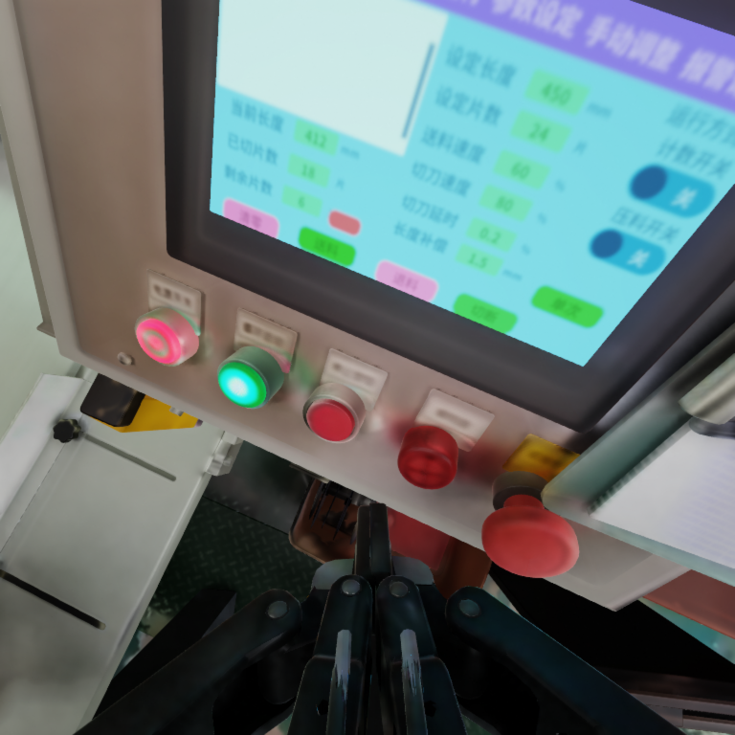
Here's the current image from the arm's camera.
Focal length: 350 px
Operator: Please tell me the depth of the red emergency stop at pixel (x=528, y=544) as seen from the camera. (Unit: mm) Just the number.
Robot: 143
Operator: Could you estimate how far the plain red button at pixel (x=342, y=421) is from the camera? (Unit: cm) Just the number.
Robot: 17
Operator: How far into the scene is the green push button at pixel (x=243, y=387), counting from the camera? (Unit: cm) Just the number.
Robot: 17
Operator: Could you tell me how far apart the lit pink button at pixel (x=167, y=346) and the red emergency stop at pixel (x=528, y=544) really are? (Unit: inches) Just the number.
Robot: 8
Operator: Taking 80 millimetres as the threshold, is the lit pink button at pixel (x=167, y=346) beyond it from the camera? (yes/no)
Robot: yes
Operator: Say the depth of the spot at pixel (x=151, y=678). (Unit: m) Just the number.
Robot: 0.07
